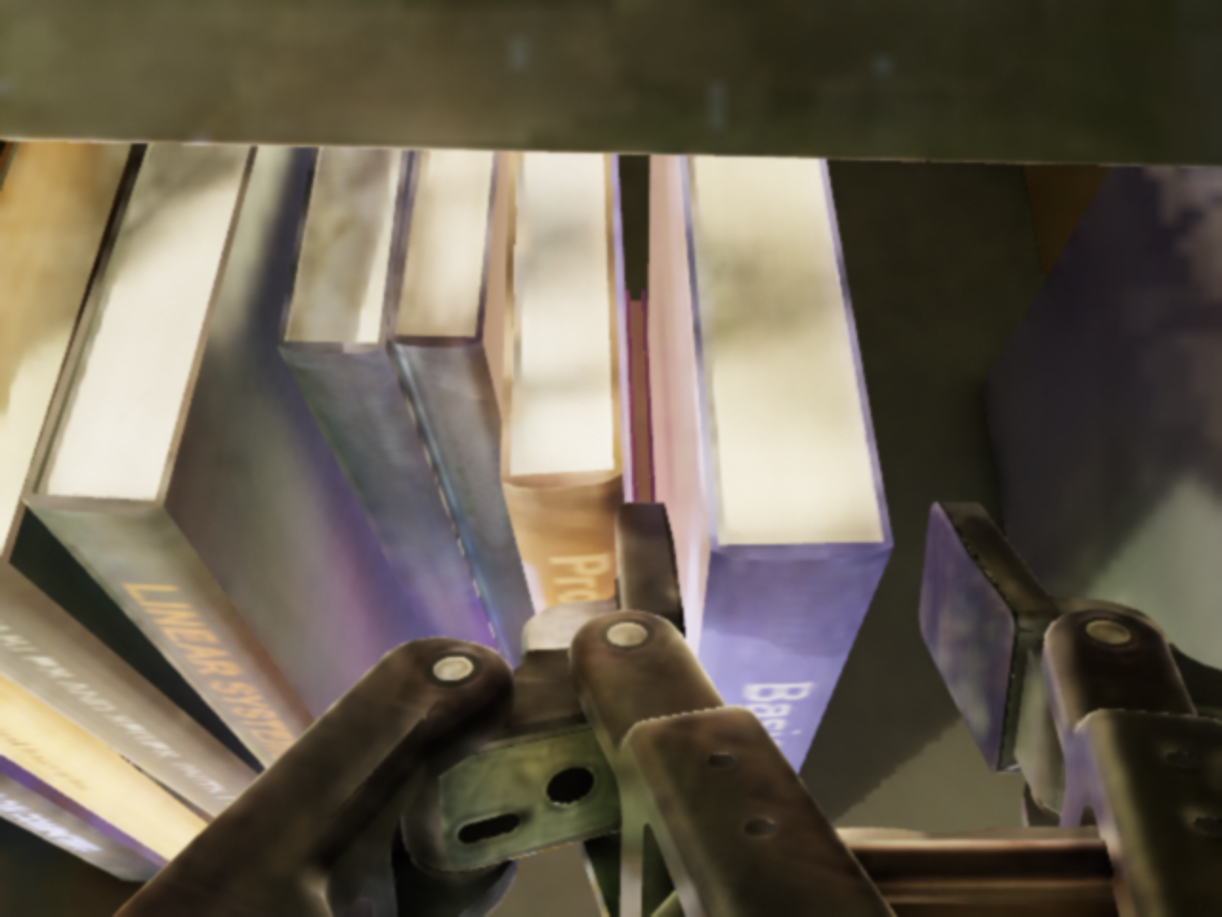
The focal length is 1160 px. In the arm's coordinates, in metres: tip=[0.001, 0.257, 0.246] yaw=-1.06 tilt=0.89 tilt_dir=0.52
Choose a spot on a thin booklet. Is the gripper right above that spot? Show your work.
Thin booklet: at (640, 470)
Where the gripper would land: (701, 866)
Gap right in the picture ≈ -0.020 m
Gap up in the picture ≈ 0.059 m
Picture right, in the arm's axes = (cos(yaw), sin(yaw)) = (cos(-1.06), sin(-1.06)) = (0.489, -0.872)
Picture up, in the arm's axes = (-sin(yaw), cos(yaw)) = (0.872, 0.489)
Move = gap right × picture right + gap up × picture up = -0.020 × (0.489, -0.872) + 0.059 × (0.872, 0.489) = (0.042, 0.046) m
New position = tip + move = (0.001, 0.257) + (0.042, 0.046) = (0.043, 0.303) m
Distance to move = √(0.042² + 0.046²) = 0.062 m
Lined up (within 0.02 m)? 0.062 ≥ 0.02, so no
